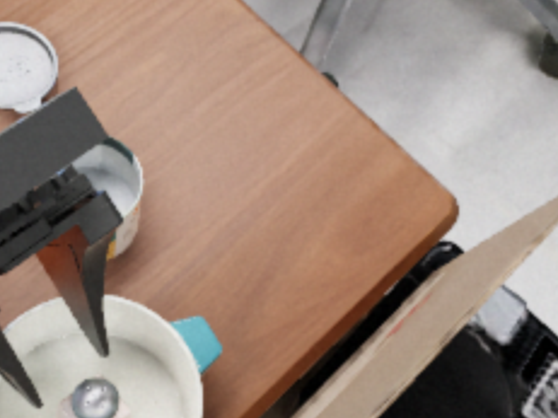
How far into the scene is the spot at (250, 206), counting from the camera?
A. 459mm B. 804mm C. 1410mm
B
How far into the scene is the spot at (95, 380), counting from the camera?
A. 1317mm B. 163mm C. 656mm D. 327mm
C
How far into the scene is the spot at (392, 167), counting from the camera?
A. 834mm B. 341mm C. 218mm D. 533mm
A
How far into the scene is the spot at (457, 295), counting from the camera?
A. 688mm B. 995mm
A
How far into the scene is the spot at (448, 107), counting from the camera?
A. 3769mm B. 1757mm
B
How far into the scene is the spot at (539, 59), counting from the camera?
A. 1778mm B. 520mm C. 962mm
A
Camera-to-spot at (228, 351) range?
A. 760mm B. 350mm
A
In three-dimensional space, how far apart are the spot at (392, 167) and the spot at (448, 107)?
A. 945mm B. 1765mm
A
